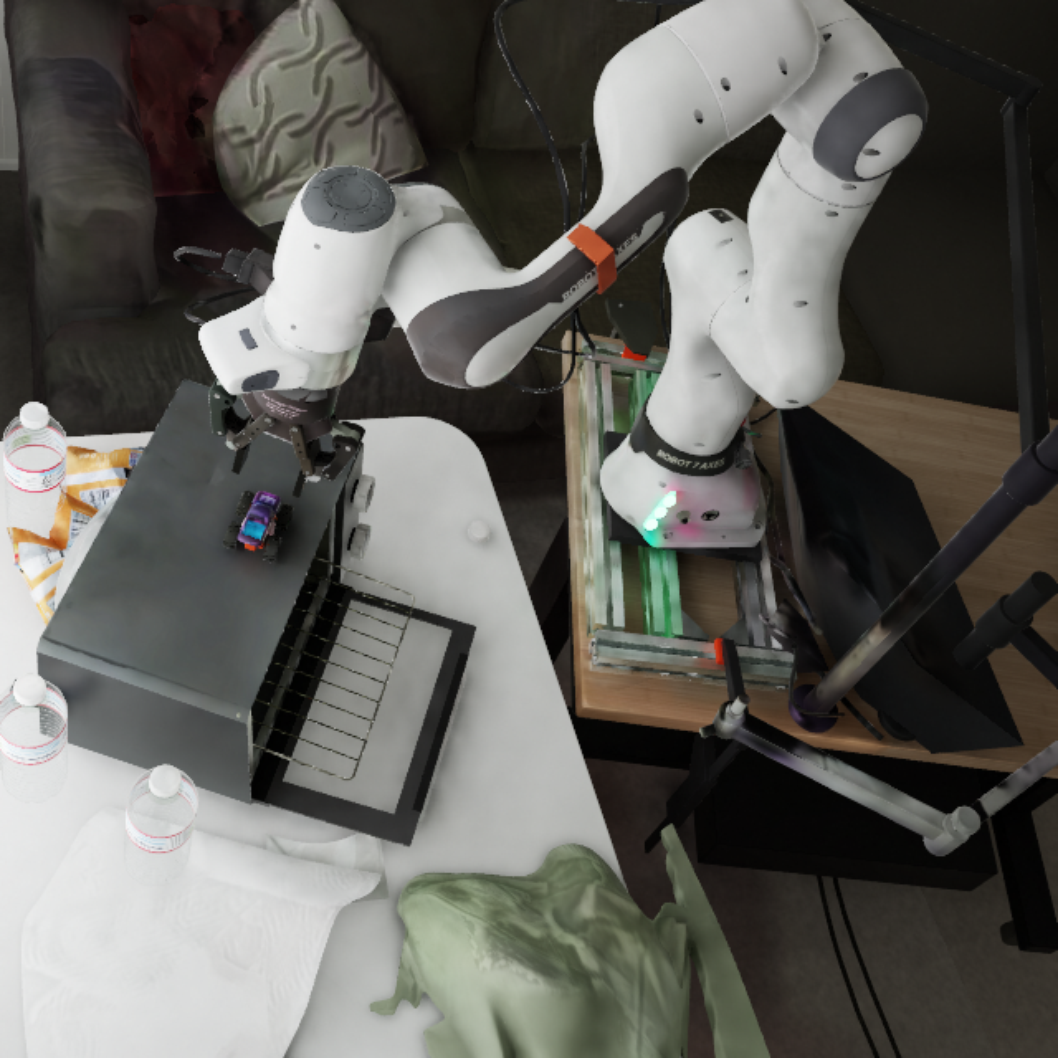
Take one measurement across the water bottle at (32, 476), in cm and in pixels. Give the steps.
Actual span ≈ 6.0 cm
Edges: (5, 476), (65, 476)
Span in the image = 65 - 5 = 60 px
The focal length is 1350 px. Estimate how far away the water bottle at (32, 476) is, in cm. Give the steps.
Distance from the camera = focal length · actual span / span in the image = 1350 · 6.0 / 60 = 135.0 cm
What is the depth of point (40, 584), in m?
1.421
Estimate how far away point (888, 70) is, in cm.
111.7
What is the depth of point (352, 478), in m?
1.441
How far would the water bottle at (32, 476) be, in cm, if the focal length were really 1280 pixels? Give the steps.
Distance from the camera = focal length · actual span / span in the image = 1280 · 6.0 / 60 = 128.0 cm
